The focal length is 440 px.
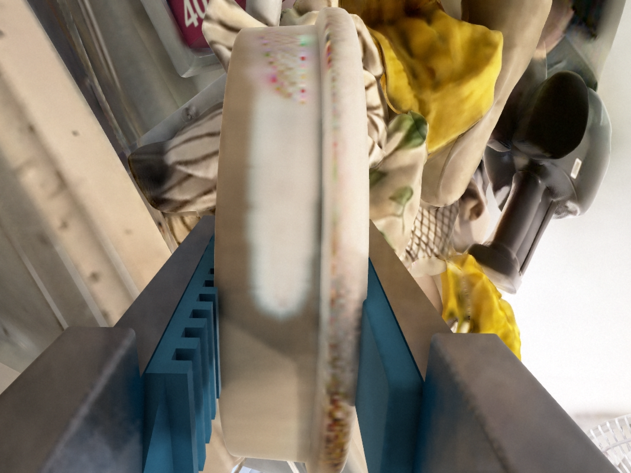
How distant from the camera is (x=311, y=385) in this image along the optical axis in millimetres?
62

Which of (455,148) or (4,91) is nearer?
(4,91)

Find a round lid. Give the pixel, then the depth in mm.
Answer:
(321, 168), 59 mm

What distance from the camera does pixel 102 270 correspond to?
8.73 inches

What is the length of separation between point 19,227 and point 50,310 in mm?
44

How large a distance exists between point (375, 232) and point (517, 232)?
0.462 meters

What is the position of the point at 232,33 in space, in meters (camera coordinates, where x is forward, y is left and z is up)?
(0.183, 0.035, 0.084)

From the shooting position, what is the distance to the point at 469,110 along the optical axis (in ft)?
0.919

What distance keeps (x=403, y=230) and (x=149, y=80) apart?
0.661 ft

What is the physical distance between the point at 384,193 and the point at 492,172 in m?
0.381

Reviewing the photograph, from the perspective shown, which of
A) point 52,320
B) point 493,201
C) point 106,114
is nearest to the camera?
point 52,320

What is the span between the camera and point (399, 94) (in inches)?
10.97

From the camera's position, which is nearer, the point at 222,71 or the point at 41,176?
the point at 41,176

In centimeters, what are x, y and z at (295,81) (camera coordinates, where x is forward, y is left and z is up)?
(6.4, 0.3, 2.2)

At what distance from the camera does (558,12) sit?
19.72 inches

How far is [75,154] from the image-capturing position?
0.694 ft

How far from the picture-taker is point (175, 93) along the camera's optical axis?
31.4 centimetres

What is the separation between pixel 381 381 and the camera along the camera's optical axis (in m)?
0.044
